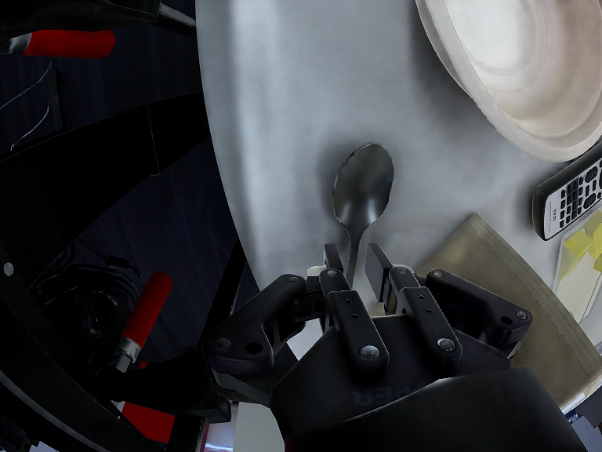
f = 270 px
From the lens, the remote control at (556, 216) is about 14.8 cm away.
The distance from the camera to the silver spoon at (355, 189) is 15.8 cm.
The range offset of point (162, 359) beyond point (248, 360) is 148.5 cm.
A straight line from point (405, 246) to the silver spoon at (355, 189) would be 6.1 cm long.
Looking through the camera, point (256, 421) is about 123.6 cm away.
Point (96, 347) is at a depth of 19.5 cm.
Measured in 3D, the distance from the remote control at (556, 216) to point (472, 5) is 16.8 cm.
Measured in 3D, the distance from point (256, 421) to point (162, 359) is 80.6 cm.
